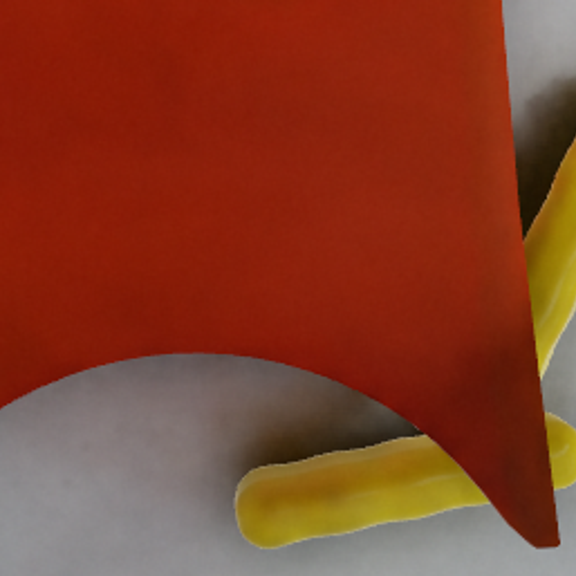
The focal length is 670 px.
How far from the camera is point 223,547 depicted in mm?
120

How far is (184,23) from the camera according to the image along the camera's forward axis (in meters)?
0.07

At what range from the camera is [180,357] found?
0.11m

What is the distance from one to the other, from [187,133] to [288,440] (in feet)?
0.20

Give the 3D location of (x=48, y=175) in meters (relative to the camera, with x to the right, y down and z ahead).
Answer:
(-0.025, -0.012, 0.068)

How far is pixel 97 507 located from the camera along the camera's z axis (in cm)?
11.6

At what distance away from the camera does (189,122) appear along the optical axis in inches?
2.69

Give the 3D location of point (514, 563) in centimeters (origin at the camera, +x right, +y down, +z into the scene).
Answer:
(3.7, 4.2, 12.3)

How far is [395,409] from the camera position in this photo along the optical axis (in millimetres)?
73

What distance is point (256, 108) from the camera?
68 millimetres

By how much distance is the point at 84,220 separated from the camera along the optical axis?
0.07m

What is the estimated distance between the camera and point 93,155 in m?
0.07

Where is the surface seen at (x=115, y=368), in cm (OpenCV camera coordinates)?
(-2.7, 1.1, 10.9)
